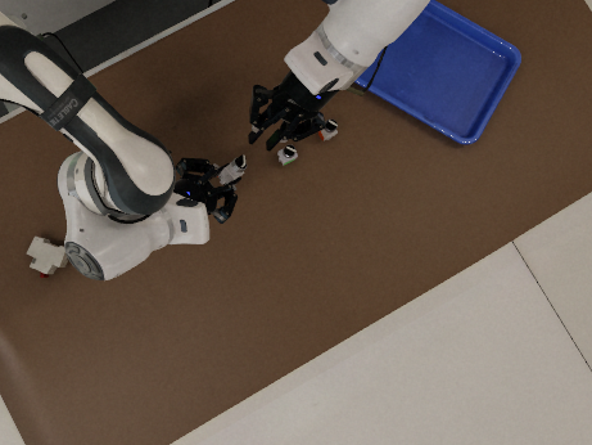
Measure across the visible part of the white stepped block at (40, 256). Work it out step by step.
Actual size ≈ 7.9 cm
Edges: (28, 250), (62, 267)
Size in pixels = sqrt((62 - 28)^2 + (267 - 250)^2) = 38 px
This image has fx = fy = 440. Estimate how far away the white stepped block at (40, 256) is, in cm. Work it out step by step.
Distance = focal length * actual size / size in pixels = 440 * 7.9 / 38 = 91.5 cm
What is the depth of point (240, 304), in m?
0.96
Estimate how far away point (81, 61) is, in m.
1.77
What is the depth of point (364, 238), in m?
0.98
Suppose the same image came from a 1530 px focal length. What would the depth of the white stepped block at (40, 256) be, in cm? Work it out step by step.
Distance = focal length * actual size / size in pixels = 1530 * 7.9 / 38 = 318.1 cm
